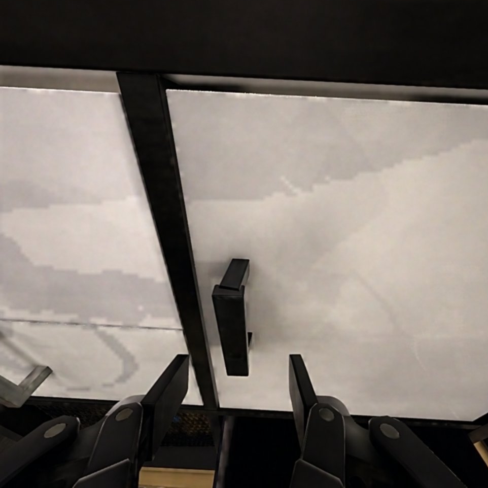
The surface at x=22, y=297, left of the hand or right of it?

left

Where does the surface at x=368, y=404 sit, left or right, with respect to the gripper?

right

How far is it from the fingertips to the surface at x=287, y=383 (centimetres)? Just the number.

12.5

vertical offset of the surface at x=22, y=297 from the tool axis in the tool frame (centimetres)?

up 3.5

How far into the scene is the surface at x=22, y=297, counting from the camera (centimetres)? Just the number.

14.1

